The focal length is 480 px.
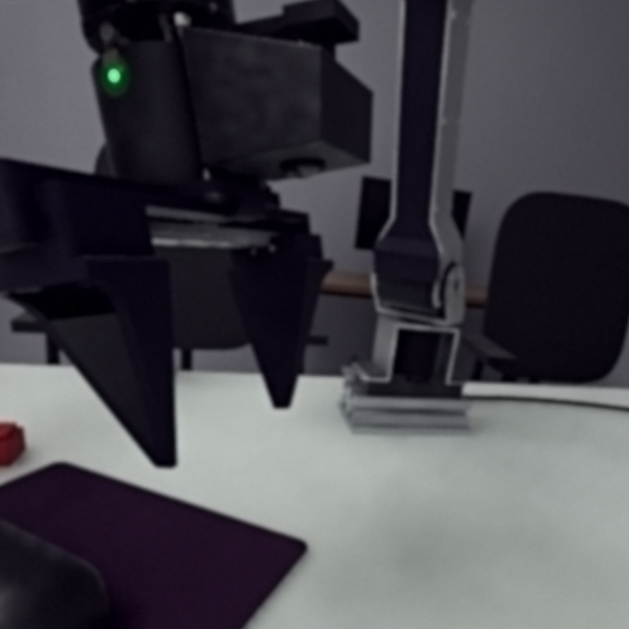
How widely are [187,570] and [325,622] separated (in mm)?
82

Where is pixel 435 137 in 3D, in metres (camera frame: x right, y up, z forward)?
(0.101, 0.125, 0.411)

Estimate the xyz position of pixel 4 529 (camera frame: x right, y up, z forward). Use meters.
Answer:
(-0.145, -0.109, 0.222)

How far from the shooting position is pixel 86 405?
479mm

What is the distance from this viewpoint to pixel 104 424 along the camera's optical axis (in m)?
0.439

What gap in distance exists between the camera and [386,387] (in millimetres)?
472

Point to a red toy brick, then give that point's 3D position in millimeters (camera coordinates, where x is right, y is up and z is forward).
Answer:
(0,441), at (-221, -103, 349)

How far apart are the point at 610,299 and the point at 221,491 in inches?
58.89

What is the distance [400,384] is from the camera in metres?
0.473

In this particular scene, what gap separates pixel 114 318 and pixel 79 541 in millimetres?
186

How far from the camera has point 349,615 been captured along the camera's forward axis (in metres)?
0.220

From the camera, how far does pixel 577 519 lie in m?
0.327

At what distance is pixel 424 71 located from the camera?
0.406m

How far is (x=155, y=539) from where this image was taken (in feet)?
0.887
